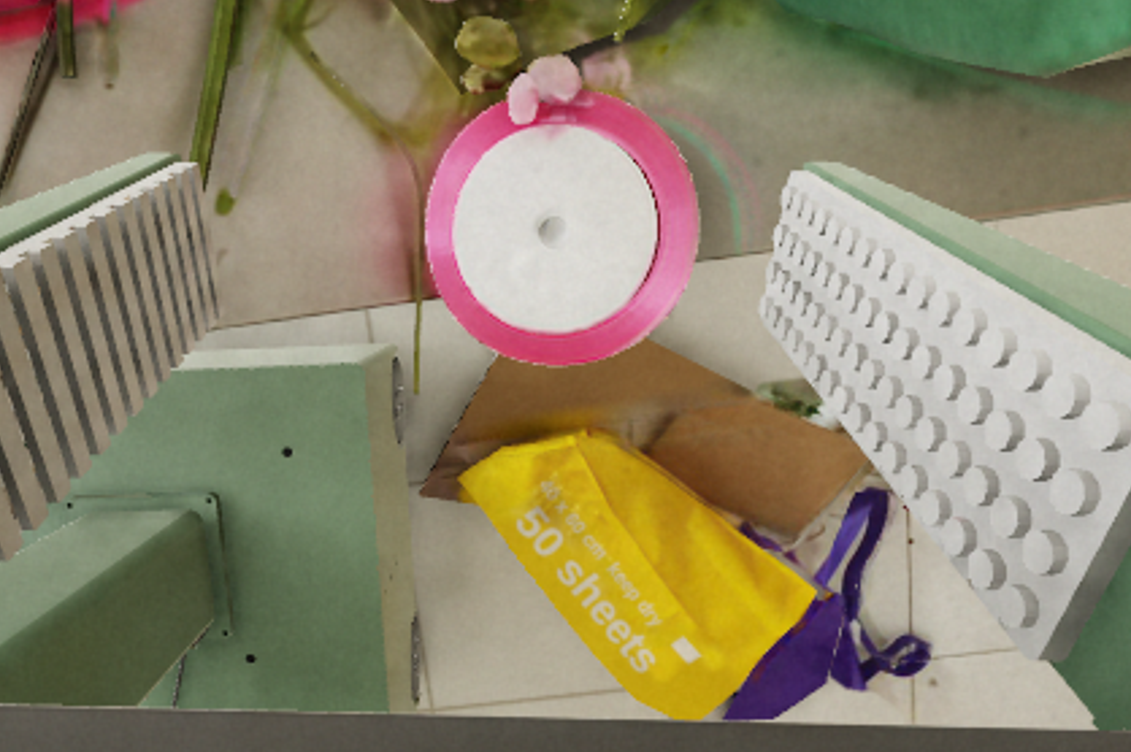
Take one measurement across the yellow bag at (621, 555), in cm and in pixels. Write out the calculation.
Physical size ≈ 25.6 cm
Opposite edges: (565, 619), (680, 490)
Size in the image = √((680 − 565)² + (619 − 490)²) = 173 px
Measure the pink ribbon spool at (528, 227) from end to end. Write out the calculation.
Physical size ≈ 7.9 cm
Opposite edges: (425, 227), (697, 227)
Size in the image = 697 − 425 = 272 px
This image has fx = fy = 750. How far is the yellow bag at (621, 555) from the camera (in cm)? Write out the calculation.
Distance from the camera = focal length × physical size / size in the image = 750 × 25.6 / 173 = 111.0 cm
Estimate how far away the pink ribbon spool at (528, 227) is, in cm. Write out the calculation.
Distance from the camera = focal length × physical size / size in the image = 750 × 7.9 / 272 = 21.8 cm
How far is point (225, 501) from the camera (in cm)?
86.9
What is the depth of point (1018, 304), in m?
0.06
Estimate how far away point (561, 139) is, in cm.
21.0
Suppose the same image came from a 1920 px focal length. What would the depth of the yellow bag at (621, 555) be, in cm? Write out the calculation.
Distance from the camera = focal length × physical size / size in the image = 1920 × 25.6 / 173 = 284.1 cm
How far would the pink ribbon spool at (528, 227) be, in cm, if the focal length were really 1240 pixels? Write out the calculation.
Distance from the camera = focal length × physical size / size in the image = 1240 × 7.9 / 272 = 36.0 cm
